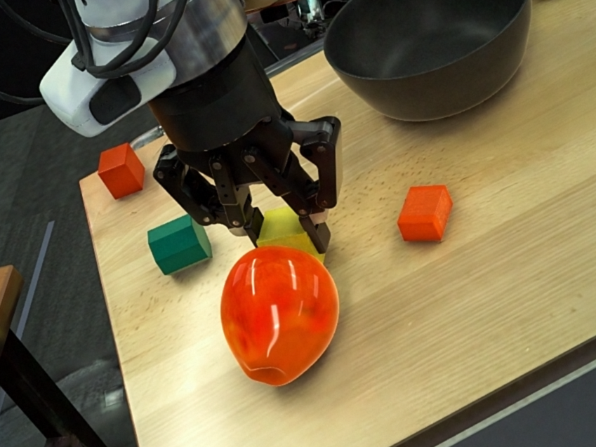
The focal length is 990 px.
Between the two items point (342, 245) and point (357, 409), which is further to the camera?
point (342, 245)

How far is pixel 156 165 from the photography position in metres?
0.680

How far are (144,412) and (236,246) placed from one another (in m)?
0.155

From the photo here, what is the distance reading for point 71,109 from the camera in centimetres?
56.4

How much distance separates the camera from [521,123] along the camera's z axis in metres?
0.745

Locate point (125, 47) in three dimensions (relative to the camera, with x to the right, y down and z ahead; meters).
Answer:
(-0.097, -0.099, 0.562)

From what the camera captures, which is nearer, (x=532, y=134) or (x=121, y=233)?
(x=532, y=134)

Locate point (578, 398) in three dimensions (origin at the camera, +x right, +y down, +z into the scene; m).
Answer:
(0.171, 0.106, 0.601)

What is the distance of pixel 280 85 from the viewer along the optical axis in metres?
0.920

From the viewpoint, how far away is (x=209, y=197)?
71.8cm

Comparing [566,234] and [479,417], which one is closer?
[479,417]

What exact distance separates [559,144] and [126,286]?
1.149 feet

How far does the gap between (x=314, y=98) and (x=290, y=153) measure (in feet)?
0.705

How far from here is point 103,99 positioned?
0.565m

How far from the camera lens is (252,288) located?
617mm

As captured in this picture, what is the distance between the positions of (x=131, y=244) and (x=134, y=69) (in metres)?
0.324

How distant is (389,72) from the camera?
85.1 centimetres
